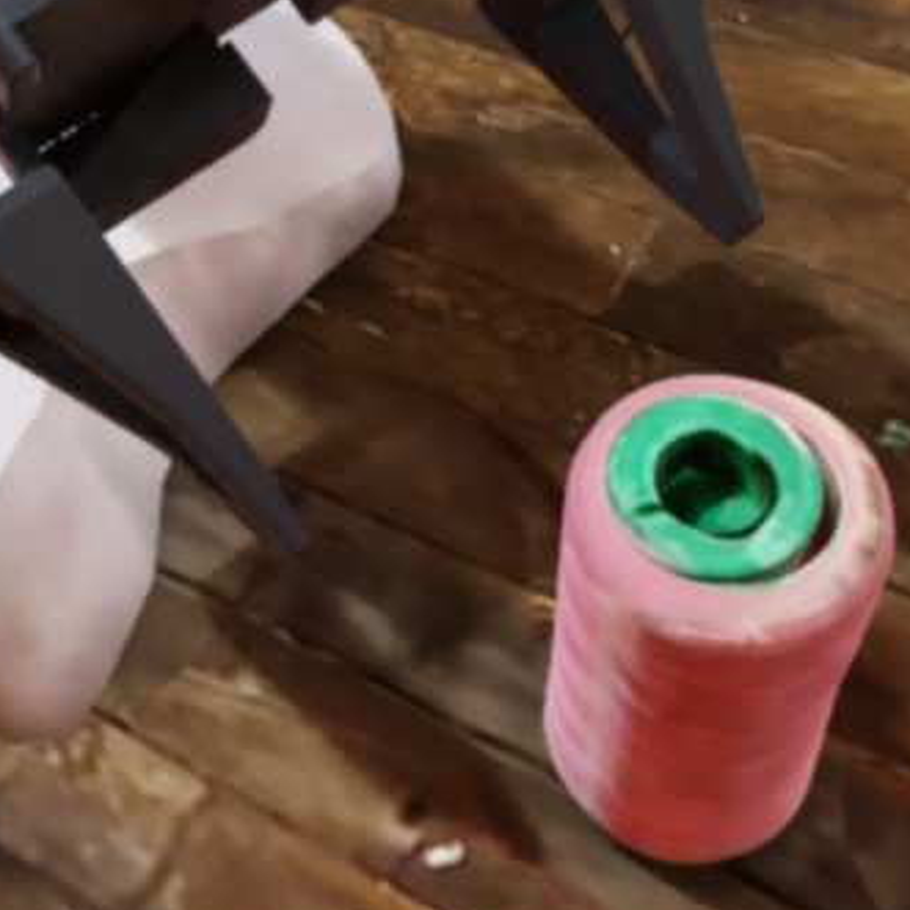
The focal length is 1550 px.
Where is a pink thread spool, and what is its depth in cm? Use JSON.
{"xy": [676, 693], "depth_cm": 23.5}
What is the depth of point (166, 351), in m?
0.25
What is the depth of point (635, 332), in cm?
37.7
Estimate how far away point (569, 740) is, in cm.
28.9
